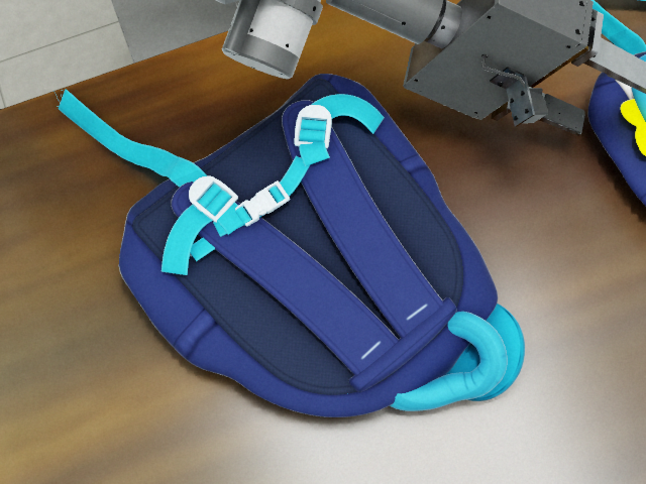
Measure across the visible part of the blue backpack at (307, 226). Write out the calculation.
True size ≈ 28.8 cm
Edges: (151, 322), (421, 157)
Apparent size = √((421 - 151)² + (322 - 157)²) = 316 px
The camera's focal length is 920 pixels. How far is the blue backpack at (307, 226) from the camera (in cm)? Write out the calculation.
Distance = focal length × true size / apparent size = 920 × 28.8 / 316 = 83.8 cm
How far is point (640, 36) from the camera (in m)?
0.947
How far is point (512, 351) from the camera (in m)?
0.799
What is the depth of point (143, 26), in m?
1.479
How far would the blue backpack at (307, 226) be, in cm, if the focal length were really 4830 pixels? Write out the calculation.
Distance = focal length × true size / apparent size = 4830 × 28.8 / 316 = 440.2 cm
